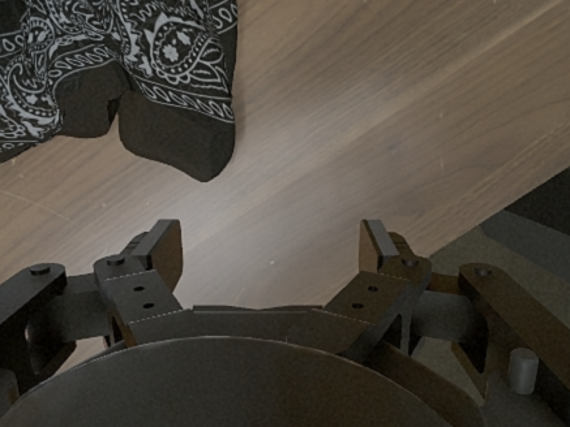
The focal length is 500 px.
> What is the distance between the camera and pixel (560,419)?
9.0 cm
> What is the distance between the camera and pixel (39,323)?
13.4 cm
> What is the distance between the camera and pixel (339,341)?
8.8 cm
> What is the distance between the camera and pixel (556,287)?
129.6 cm
